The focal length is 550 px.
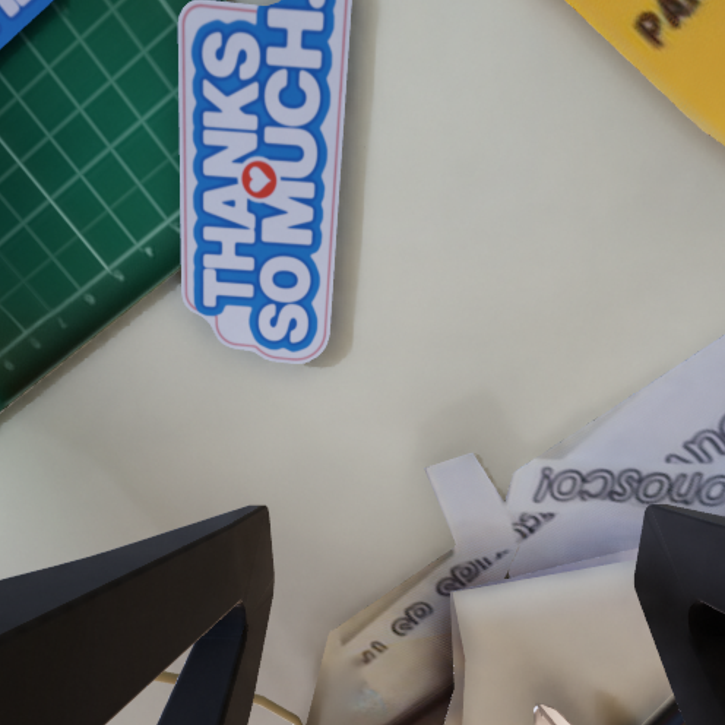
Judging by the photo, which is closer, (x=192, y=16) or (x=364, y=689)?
(x=192, y=16)

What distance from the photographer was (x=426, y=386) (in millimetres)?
147

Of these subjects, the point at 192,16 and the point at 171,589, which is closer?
the point at 171,589

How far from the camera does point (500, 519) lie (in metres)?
0.153

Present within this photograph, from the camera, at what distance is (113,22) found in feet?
0.434

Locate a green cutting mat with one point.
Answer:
[41,206]

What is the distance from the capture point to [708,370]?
140 mm

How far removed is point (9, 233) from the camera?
0.473ft

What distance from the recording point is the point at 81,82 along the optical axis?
0.445 ft

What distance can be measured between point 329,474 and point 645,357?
0.302ft

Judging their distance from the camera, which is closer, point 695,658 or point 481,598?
point 695,658

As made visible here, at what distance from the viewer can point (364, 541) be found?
0.159 meters

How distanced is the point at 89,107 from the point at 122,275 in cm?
3.8

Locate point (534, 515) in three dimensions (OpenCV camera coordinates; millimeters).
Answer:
(50, 45, 152)

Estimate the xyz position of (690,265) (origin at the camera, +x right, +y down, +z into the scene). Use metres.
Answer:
(0.084, -0.024, 0.136)

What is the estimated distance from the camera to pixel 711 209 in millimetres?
133

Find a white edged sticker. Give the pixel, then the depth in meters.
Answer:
(237,230), 0.138 meters

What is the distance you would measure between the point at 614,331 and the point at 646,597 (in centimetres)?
8.3

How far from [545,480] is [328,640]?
8.4 cm
